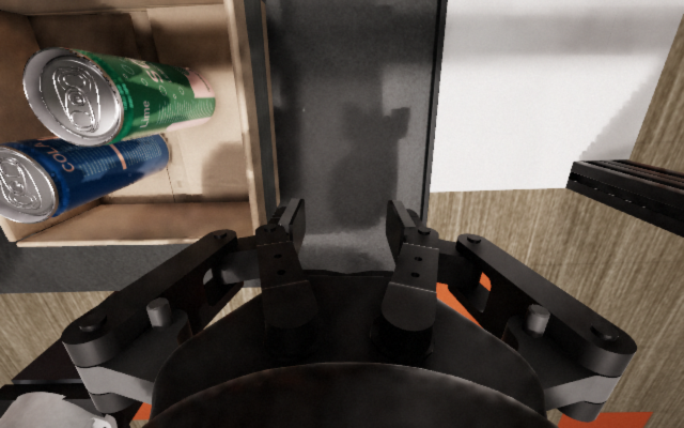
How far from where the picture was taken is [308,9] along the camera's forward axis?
251mm

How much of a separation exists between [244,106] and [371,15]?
0.503 feet

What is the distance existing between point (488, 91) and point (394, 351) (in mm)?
303

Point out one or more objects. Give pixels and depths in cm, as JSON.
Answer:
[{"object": "green can", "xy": [55, 80], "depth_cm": 15.5}]

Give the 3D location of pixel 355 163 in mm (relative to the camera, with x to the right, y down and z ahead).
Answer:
(15, -56, 306)

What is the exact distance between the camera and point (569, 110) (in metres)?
0.289

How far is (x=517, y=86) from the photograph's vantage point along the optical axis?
280 mm

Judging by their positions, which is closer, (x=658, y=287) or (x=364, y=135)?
(x=364, y=135)

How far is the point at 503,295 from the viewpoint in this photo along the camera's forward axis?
3.50 inches

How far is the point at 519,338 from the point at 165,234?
269mm

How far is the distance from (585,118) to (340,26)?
0.270 metres

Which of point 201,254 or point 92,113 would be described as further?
point 92,113

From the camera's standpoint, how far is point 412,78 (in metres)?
0.273

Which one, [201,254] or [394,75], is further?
[394,75]

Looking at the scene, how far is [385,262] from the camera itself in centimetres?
35.7

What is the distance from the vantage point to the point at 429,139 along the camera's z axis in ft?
0.950

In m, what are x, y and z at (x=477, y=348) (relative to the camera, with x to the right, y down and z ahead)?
(0.031, 0.031, 0.064)

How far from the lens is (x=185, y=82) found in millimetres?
224
